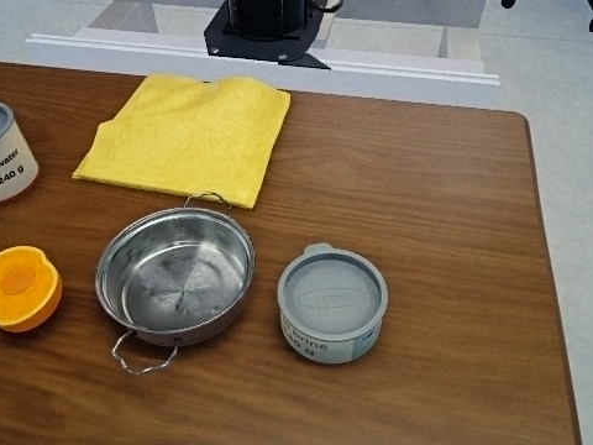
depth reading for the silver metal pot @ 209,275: 0.340 metres
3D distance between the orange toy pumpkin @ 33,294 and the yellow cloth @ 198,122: 0.201 metres
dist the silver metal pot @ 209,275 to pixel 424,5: 0.486 metres
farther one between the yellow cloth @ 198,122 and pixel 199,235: The yellow cloth @ 198,122
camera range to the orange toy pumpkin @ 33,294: 0.299 metres
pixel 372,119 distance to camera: 0.459 metres
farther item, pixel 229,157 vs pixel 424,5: Pixel 424,5
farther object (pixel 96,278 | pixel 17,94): Pixel 17,94
